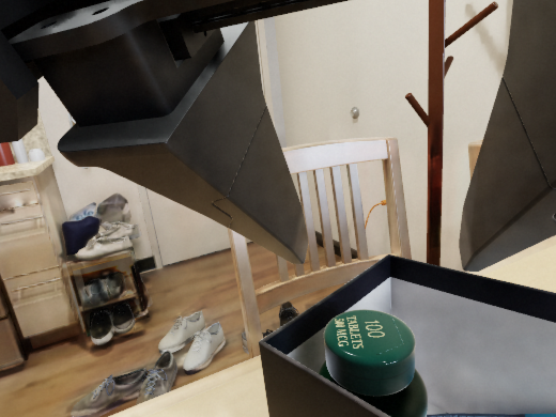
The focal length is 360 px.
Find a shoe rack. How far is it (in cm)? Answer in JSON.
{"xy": [119, 290], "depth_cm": 180.7}
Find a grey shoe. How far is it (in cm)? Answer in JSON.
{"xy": [104, 398], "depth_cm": 126.7}
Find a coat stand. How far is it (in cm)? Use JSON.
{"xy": [434, 228], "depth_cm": 115.3}
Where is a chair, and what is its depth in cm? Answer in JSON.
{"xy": [278, 292], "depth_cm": 86.8}
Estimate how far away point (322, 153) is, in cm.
88.4
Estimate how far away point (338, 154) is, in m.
0.89
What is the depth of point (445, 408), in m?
0.24
